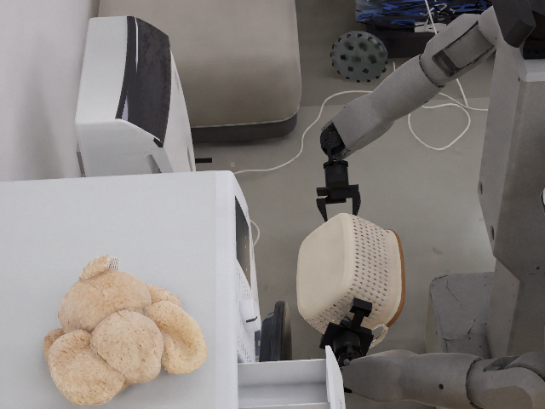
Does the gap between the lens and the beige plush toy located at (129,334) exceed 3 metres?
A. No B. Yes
A
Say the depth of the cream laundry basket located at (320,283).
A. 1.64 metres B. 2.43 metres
B
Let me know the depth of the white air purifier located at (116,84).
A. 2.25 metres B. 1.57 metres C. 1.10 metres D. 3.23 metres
A
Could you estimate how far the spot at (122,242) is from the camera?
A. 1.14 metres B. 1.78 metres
B
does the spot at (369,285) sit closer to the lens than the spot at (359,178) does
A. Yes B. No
A
